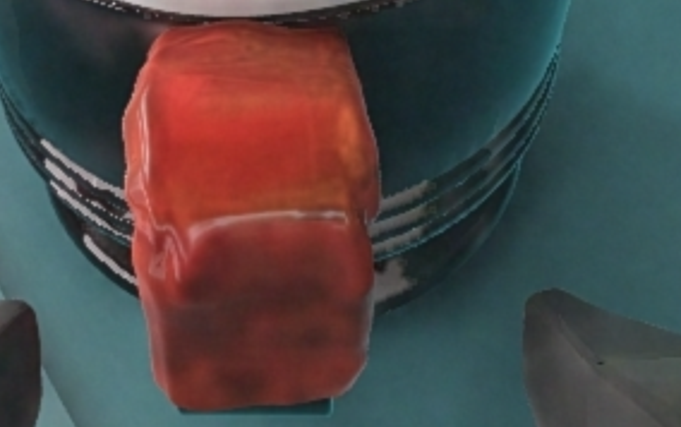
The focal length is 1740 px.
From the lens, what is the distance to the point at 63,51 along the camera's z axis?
0.18m

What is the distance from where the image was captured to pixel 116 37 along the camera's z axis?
172mm

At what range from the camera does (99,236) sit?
0.23 metres

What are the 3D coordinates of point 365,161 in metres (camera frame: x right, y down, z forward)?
(0.002, -0.005, 0.154)

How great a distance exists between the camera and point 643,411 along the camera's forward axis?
0.416 ft

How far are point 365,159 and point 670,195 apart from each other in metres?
0.09

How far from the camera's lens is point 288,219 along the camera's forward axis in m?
0.15

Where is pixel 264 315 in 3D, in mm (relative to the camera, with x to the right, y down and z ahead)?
(-7, 9, 160)

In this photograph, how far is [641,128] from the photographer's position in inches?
9.51

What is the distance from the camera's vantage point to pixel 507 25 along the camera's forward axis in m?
0.18

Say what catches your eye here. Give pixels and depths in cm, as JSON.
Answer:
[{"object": "black container", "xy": [308, 161], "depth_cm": 15.4}]

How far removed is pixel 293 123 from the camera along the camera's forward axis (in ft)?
0.51
